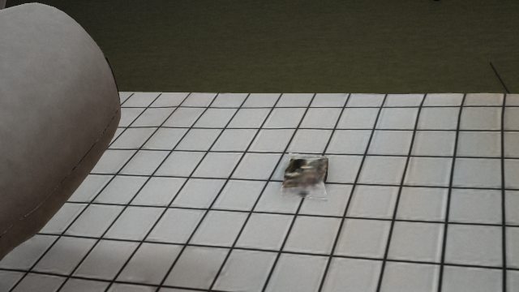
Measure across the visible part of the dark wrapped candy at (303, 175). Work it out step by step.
True size ~ 3.8 cm
Edges: (283, 175), (327, 176)
Size in the image = sqrt((327 - 283)**2 + (176 - 175)**2) = 44 px
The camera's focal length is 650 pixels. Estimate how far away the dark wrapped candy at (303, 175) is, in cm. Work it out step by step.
Distance from the camera = focal length * true size / size in the image = 650 * 3.8 / 44 = 56.1 cm
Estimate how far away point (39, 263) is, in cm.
50.8
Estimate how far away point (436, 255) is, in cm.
44.7
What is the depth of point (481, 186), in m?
0.513
